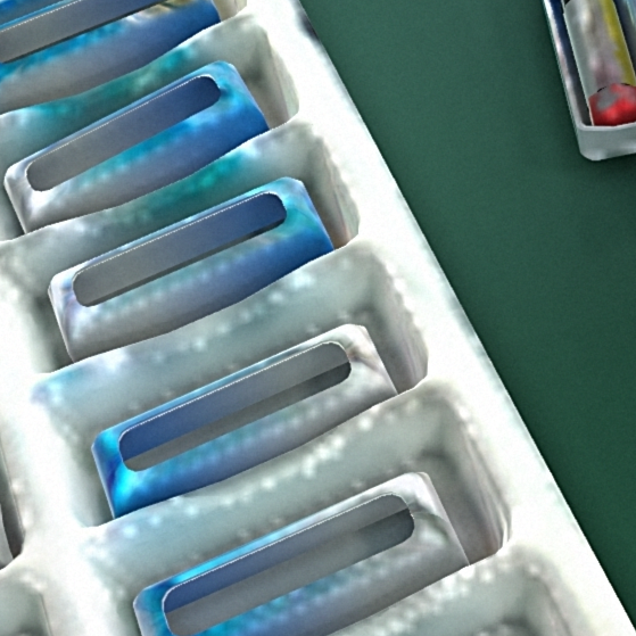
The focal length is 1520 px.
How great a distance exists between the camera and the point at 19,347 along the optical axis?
1.382 feet

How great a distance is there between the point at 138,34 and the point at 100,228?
0.241ft

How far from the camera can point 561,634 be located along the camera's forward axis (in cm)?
34.9

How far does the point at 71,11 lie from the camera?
49.1 cm

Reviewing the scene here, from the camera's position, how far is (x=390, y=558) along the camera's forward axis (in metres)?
0.360

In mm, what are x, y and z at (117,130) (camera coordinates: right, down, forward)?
(-62, -58, 465)

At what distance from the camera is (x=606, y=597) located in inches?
13.61

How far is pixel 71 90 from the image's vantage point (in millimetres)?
487

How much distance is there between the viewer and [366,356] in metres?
0.393

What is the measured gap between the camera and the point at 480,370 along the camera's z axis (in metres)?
0.384

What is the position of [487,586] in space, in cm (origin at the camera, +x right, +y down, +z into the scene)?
(3.9, 6.2, 35.7)
